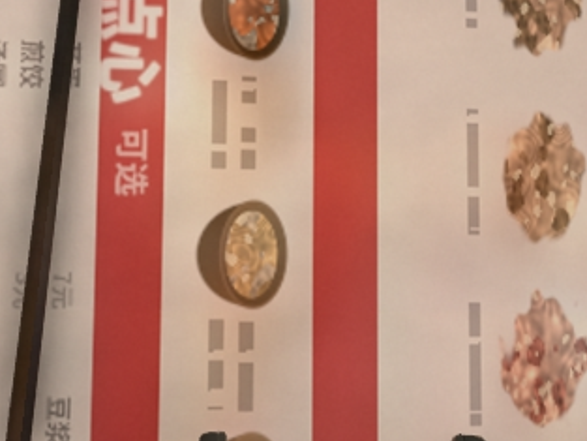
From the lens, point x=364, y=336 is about twenty-four centimetres away.
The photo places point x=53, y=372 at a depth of twenty-three centimetres.
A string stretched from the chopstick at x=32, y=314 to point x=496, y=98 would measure fifteen centimetres.
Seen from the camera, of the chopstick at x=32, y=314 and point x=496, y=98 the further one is point x=496, y=98.
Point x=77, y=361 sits twenty-three centimetres from the camera.
